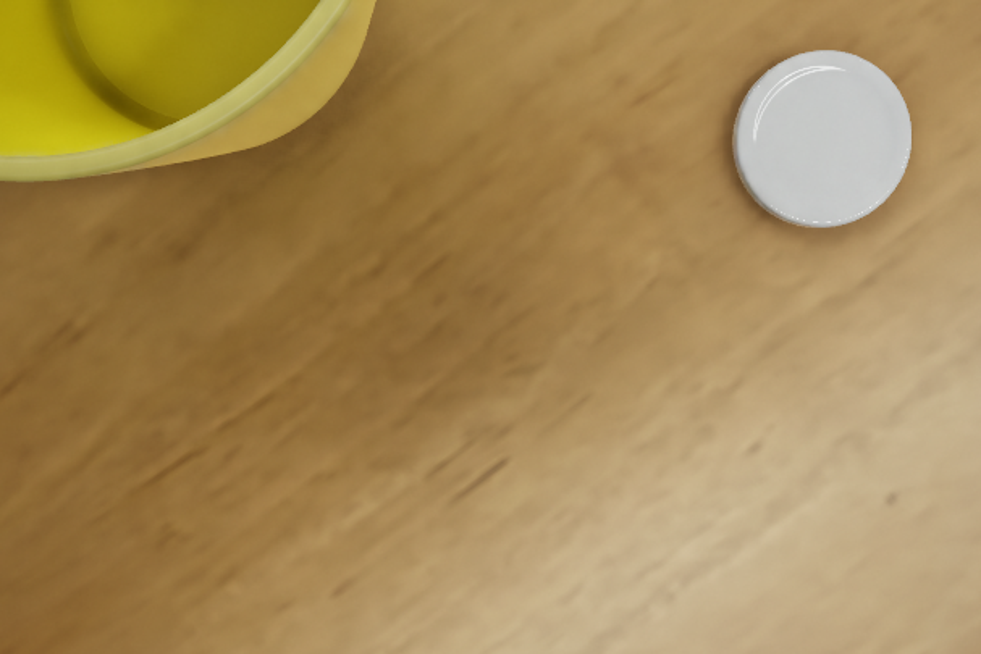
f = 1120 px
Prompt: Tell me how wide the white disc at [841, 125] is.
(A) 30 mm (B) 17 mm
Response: (A)

